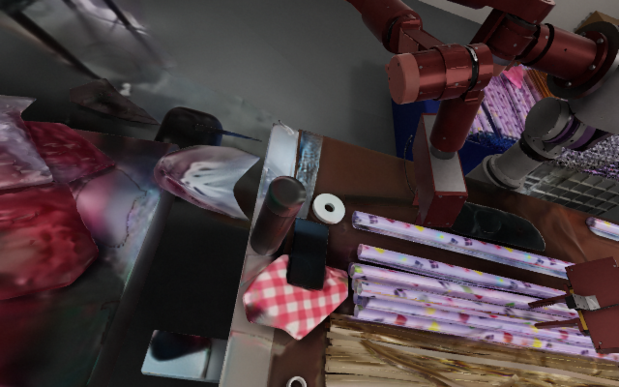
How far are the glossy plastic wrapper at (x=197, y=164) and the spot at pixel (x=509, y=150) from each other?
[a] 97.6 cm [b] 21.6 cm [c] 45.9 cm [d] 10.2 cm
Answer: a
How far from the camera would you say the purple paper roll at (x=515, y=254) is?
[a] 61.6 cm [b] 93.3 cm [c] 141.5 cm [d] 40.6 cm
Answer: b
What depth would a depth sensor at the camera report for the glossy plastic wrapper at (x=197, y=164)?
[a] 54.6 cm [b] 93.2 cm
Answer: b
The spot at pixel (x=191, y=172) vs the spot at pixel (x=431, y=67): how much deeper into the scene is the first?
[a] 54.4 cm [b] 107.5 cm
Answer: a
The black thermos at (x=274, y=224) or the spot at pixel (x=183, y=325): which one is nearer the camera?
[a] the black thermos at (x=274, y=224) [b] the spot at pixel (x=183, y=325)
Answer: a
Tell me the distance between the camera and the red checked cloth at (x=268, y=308).
[a] 34.6 cm [b] 65.1 cm [c] 230.8 cm [d] 122.6 cm
Answer: b
Less than 100 cm from the camera: is that where the spot at pixel (x=370, y=118) is?
[a] Yes [b] No
Answer: b
